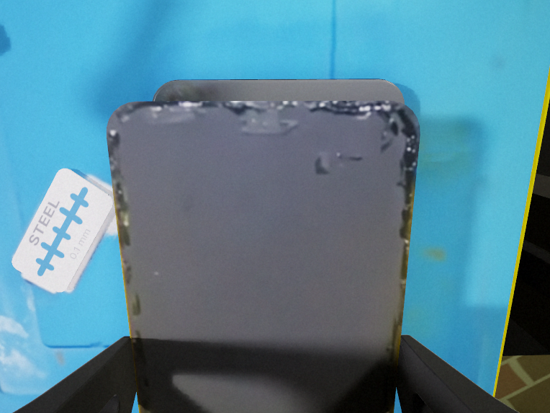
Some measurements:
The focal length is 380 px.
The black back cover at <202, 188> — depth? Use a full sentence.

From the viewpoint of this photo, the black back cover at <202, 188> is 9.2 centimetres away.

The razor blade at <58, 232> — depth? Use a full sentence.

From the viewpoint of this photo, the razor blade at <58, 232> is 12.6 centimetres away.

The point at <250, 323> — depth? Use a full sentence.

From the viewpoint of this photo, the point at <250, 323> is 10.2 centimetres away.

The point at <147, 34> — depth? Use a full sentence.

From the viewpoint of this photo, the point at <147, 34> is 11.4 centimetres away.

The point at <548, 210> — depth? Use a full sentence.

From the viewpoint of this photo, the point at <548, 210> is 35.9 centimetres away.

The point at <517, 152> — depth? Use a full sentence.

From the viewpoint of this photo, the point at <517, 152> is 12.3 centimetres away.

